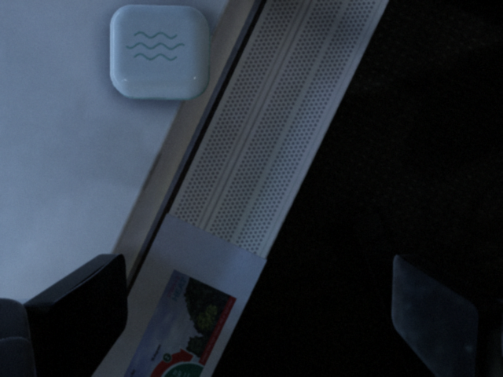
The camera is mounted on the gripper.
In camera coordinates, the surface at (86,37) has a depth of 20 cm.
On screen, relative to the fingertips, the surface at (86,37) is higher.
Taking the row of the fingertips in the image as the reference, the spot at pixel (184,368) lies below it.
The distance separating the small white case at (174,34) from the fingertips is 13 cm.
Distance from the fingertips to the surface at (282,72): 30 cm.
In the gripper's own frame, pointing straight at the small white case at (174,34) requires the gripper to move up.
